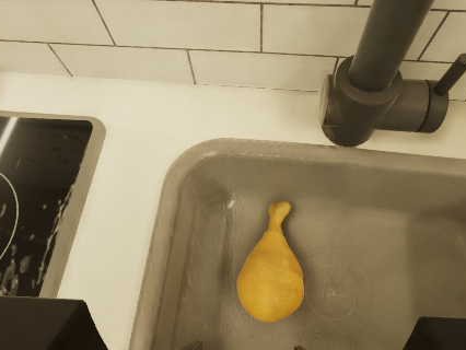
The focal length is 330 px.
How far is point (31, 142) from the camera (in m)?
0.235
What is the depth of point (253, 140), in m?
0.227
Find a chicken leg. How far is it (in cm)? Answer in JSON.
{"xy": [268, 300], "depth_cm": 21.6}
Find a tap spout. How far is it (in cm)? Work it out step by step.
Location: (387, 47)
Endpoints: (364, 26), (408, 50)
Size in the image = √((408 - 364)² + (50 - 26)²) = 50 px
True size ≈ 2.3 cm
Distance from the camera = focal length · true size / size in the image = 330 · 2.3 / 50 = 15.2 cm
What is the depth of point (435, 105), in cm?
18.9
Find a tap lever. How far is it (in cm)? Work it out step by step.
Location: (457, 67)
Endpoints: (418, 132), (454, 61)
Size in the image = √((454 - 418)² + (132 - 61)²) = 80 px
True size ≈ 4.4 cm
Distance from the camera = focal length · true size / size in the image = 330 · 4.4 / 80 = 18.2 cm
